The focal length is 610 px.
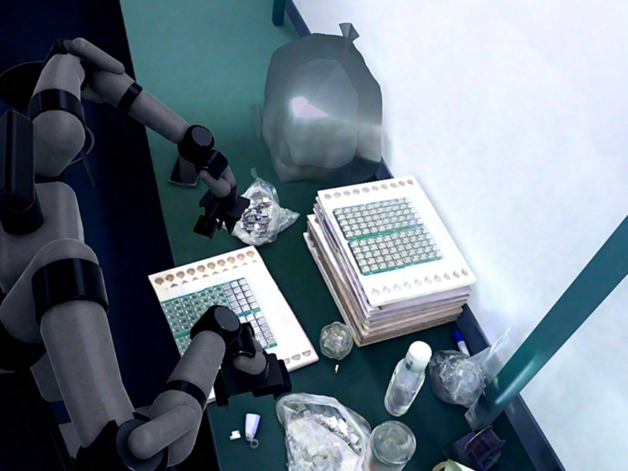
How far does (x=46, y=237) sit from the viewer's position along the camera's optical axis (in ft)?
2.974

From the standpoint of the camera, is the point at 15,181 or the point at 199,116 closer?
the point at 15,181

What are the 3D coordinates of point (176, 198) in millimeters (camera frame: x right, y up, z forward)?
(-392, 106, 1741)

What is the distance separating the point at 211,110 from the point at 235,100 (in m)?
0.098

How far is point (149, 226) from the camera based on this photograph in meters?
2.645

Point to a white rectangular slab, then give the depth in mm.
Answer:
(265, 294), 1530 mm

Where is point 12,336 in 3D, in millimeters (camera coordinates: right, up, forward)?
(-409, -138, 827)

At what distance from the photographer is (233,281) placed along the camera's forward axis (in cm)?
153.7

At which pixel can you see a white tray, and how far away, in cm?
(223,261), 159.7 cm

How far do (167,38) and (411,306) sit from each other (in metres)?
1.498

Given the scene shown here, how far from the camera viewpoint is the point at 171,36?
233.0cm

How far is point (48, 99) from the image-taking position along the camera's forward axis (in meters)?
0.990

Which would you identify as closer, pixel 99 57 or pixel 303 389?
pixel 99 57

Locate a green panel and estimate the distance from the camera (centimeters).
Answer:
(232,298), 150.2 centimeters

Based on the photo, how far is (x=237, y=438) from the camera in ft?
4.194

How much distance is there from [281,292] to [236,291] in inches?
4.66

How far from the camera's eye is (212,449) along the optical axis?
2.012m

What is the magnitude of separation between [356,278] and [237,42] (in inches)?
51.75

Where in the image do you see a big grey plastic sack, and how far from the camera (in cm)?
(331, 136), 173.2 cm

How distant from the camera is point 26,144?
848mm

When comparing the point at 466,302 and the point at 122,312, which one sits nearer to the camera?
the point at 466,302
